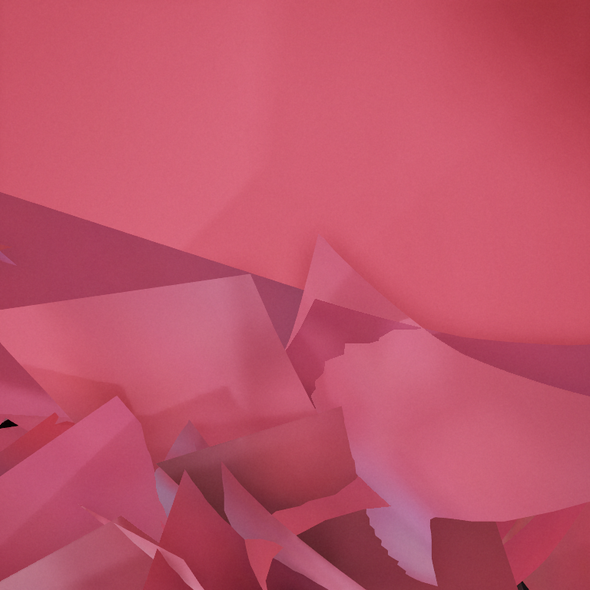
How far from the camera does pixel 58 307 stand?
2.5 cm

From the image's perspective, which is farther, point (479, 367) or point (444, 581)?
point (444, 581)

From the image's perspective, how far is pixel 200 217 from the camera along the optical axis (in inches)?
0.91

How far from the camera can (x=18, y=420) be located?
7.1cm

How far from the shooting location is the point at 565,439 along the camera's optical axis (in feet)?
0.05

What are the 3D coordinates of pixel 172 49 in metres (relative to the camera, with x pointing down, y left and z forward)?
(-0.013, 0.006, 0.022)

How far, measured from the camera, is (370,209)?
2.5cm

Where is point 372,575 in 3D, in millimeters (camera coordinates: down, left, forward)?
(25, -7, 38)

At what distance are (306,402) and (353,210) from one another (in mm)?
12

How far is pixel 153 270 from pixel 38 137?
5.4 centimetres

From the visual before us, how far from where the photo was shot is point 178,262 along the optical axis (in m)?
0.07

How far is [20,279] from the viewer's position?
7.3 cm

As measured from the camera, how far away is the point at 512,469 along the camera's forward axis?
0.02 meters

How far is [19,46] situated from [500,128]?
0.03m

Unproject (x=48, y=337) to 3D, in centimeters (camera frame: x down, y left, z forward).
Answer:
(0.3, 1.6, 2.7)

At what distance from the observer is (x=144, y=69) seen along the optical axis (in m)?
0.02

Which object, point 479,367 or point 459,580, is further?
point 459,580

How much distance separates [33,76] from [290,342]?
20 millimetres

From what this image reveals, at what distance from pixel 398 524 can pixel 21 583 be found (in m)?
0.03
